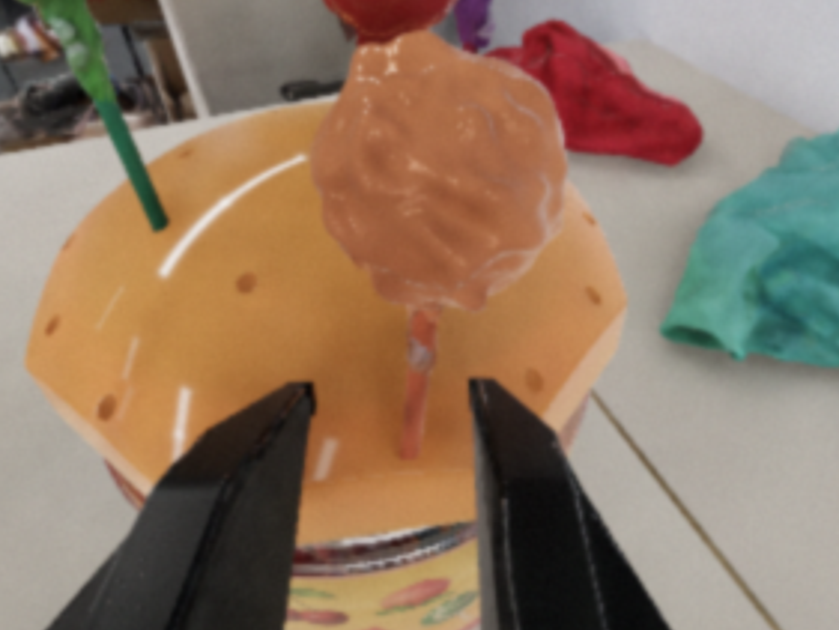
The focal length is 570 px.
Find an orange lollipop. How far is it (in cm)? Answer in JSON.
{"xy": [395, 162], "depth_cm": 5.1}
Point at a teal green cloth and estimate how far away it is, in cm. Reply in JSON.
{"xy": [831, 213], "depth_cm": 38.1}
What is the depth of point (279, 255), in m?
0.12
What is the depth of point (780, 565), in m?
0.29
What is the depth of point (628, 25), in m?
0.82
